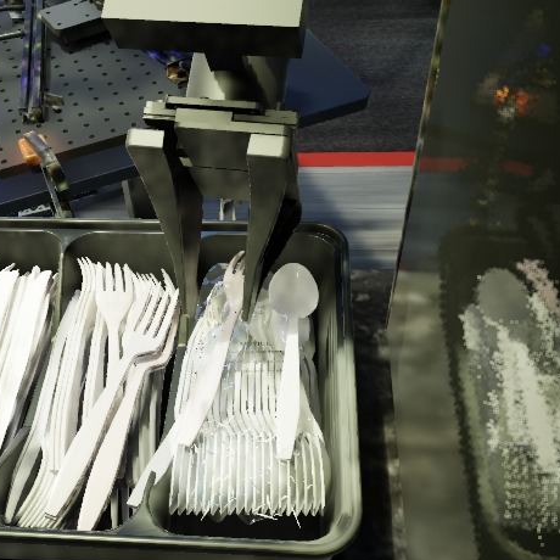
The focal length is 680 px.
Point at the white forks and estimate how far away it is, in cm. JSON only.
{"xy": [76, 457], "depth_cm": 39.7}
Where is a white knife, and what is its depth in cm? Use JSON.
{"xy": [12, 491], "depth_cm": 39.9}
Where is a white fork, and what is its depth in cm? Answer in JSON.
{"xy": [199, 396], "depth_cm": 40.9}
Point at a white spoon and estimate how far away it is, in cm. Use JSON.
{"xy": [296, 304], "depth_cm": 46.2}
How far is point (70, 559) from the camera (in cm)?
40.1
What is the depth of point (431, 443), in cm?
32.9
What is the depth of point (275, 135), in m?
0.336
